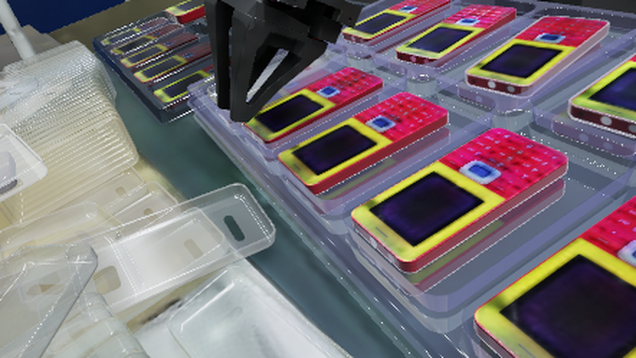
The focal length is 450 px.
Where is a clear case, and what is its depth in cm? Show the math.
Position in the image: (153, 255)
Edges: (116, 269), (260, 205)
Apparent size = sqrt((260 - 116)^2 + (269 - 205)^2) = 158 px
True size: about 10.2 cm
Depth = focal length * true size / apparent size = 450 * 10.2 / 158 = 29.1 cm
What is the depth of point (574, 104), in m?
0.295
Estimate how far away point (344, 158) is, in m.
0.313
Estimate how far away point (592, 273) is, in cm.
19.7
